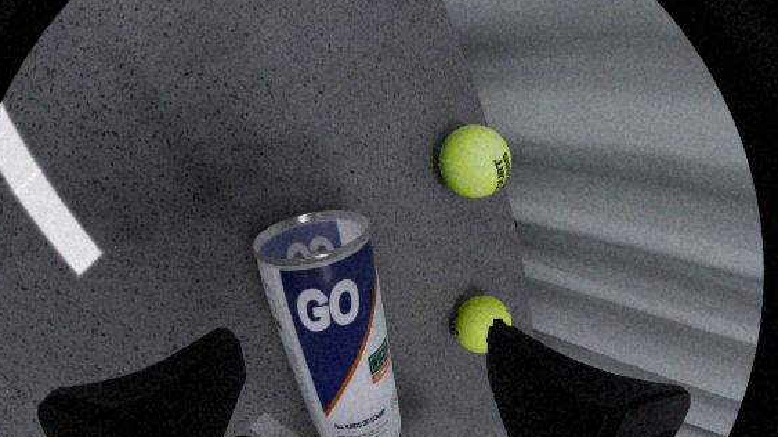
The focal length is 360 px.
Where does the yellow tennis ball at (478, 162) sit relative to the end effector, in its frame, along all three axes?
Right: 95 millimetres; up: 52 millimetres; forward: 186 millimetres
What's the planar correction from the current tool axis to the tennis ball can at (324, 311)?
Left: 23 millimetres; down: 24 millimetres
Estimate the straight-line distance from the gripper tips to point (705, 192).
363 millimetres
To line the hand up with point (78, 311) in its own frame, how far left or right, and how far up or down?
Left: 174 millimetres; down: 18 millimetres
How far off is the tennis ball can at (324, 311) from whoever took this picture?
199 millimetres
